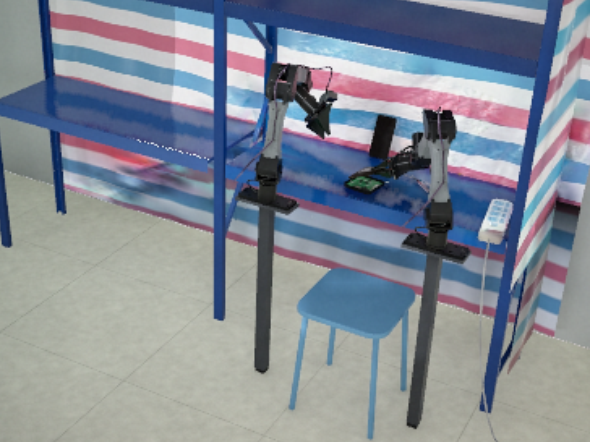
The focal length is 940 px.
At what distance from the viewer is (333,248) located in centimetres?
400.8

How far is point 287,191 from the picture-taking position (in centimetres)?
345.4

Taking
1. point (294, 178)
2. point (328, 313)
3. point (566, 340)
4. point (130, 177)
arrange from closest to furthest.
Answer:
point (328, 313) < point (294, 178) < point (566, 340) < point (130, 177)

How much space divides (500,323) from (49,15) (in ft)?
7.79

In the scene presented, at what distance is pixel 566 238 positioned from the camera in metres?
3.48

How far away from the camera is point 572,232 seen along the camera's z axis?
3462mm

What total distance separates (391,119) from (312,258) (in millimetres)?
783

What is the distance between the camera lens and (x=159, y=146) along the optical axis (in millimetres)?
3658

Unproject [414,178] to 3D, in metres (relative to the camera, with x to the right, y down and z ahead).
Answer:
(0.441, -0.156, 3.483)

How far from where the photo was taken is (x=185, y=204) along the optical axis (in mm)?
4296

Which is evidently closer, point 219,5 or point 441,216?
point 441,216

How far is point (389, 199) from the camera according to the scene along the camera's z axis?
3336mm

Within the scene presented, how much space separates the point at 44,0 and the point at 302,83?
1418 millimetres

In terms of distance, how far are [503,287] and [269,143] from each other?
36.59 inches

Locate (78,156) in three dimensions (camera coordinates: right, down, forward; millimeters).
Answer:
(-1027, -308, 4489)

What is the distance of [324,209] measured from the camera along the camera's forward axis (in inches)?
154.99

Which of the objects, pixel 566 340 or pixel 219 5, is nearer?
pixel 219 5
